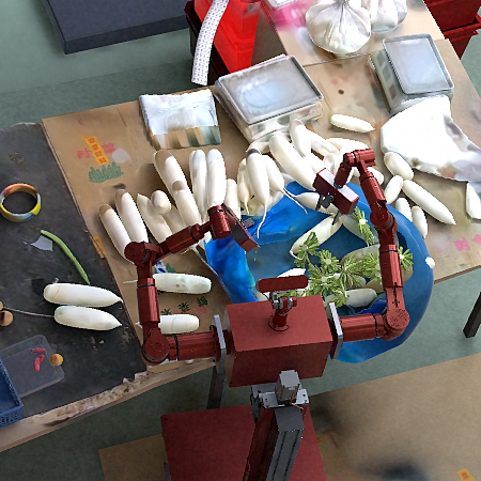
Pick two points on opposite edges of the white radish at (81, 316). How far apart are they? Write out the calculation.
Real size ≈ 21.3 cm
Opposite edges: (54, 314), (118, 321)
Apparent size = √((118 − 54)² + (321 − 314)²) = 64 px
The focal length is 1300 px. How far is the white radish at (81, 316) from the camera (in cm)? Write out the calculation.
Distance from the camera = focal length × real size / apparent size = 1300 × 21.3 / 64 = 432.7 cm
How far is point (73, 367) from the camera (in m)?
4.269
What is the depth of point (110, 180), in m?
4.734
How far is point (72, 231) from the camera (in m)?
4.591
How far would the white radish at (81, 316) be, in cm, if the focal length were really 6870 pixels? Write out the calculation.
Distance from the camera = focal length × real size / apparent size = 6870 × 21.3 / 64 = 2286.4 cm
